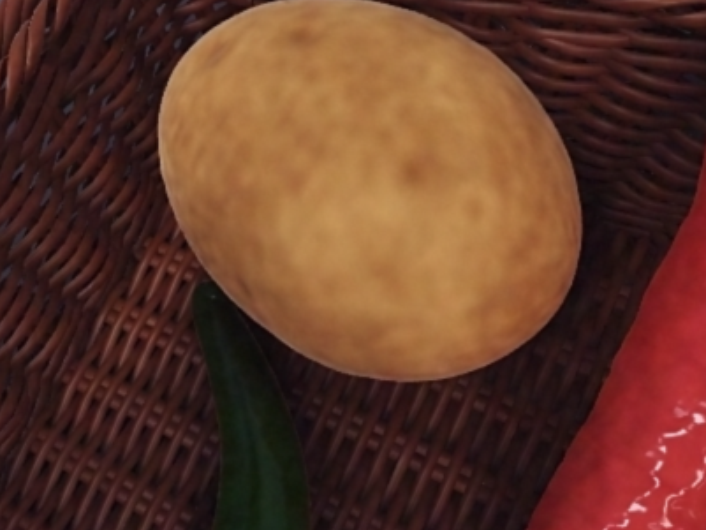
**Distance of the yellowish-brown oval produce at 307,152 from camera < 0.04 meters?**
no

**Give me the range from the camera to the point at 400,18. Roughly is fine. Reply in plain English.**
Looks like 0.12 meters.

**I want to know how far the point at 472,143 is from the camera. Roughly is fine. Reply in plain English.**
About 0.11 meters from the camera.

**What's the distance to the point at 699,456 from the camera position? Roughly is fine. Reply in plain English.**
I'd say 0.10 meters.

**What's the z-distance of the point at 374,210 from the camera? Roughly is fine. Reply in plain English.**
I'd say 0.10 meters.

